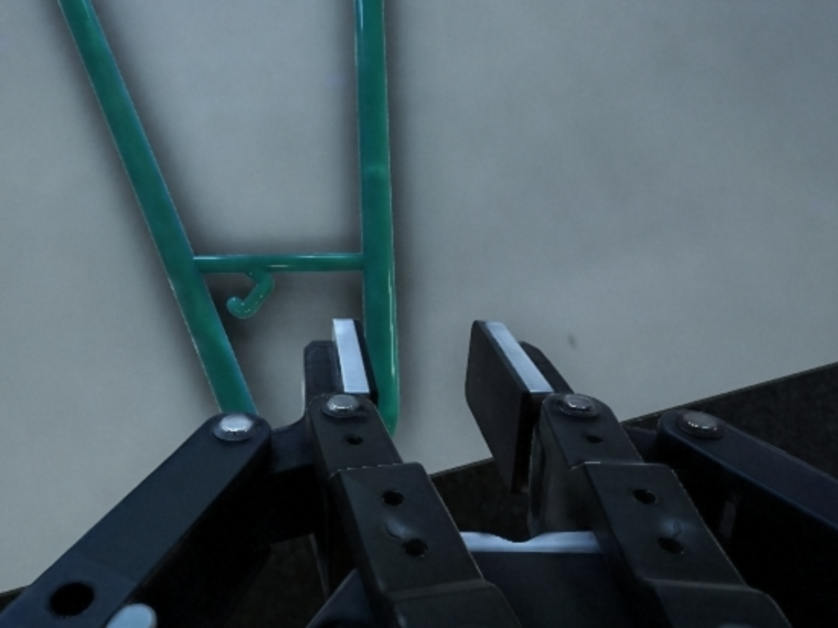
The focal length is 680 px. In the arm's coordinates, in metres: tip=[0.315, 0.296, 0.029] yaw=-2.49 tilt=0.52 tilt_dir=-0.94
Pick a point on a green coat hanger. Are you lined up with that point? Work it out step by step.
Green coat hanger: at (204, 322)
Going straight down, the gripper lands at: (394, 358)
Error right in the picture ≈ -0.051 m
Error up in the picture ≈ 0.010 m
Picture right, in the arm's axes = (cos(yaw), sin(yaw)) = (cos(-2.49), sin(-2.49)) = (-0.795, -0.606)
Picture up, in the arm's axes = (-sin(yaw), cos(yaw)) = (0.606, -0.795)
Move = error right * picture right + error up * picture up = -0.051 * (-0.795, -0.606) + 0.010 * (0.606, -0.795) = (0.047, 0.023) m
Target = tip + move = (0.315, 0.296) + (0.047, 0.023) = (0.362, 0.319) m
Length of the move = sqrt(0.047^2 + 0.023^2) = 0.052 m
Lined up (within 0.02 m)? 0.052 >= 0.02, so no
